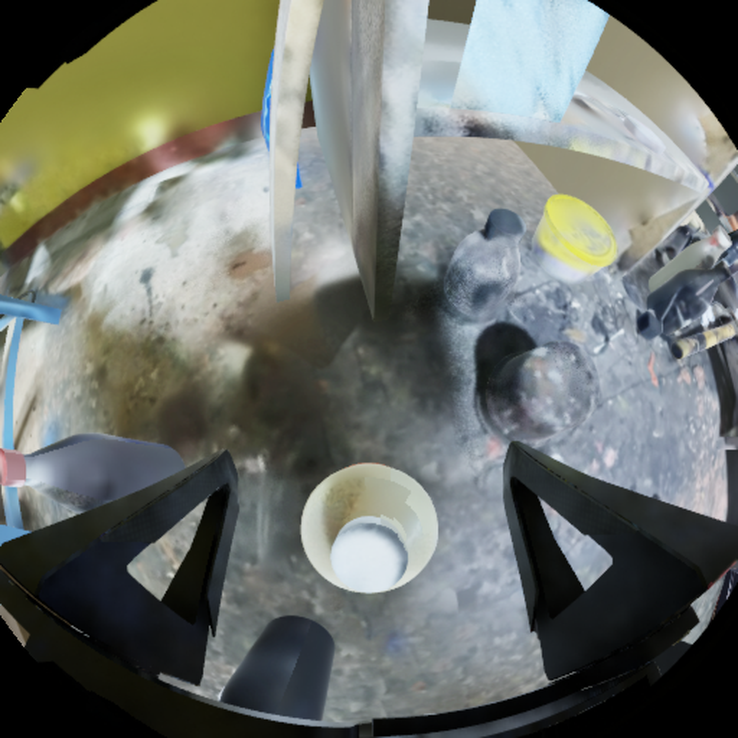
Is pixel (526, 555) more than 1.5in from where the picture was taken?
Yes
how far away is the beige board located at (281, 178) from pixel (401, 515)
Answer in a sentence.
Going straight from pixel (401, 515) to the beige board located at (281, 178) covers 8in.
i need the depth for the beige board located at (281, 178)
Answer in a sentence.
From the lens, the beige board located at (281, 178) is about 6in away.
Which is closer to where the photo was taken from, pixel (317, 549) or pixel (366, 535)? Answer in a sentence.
Comparing pixel (317, 549) and pixel (366, 535), the smaller distance from the camera belongs to pixel (366, 535).
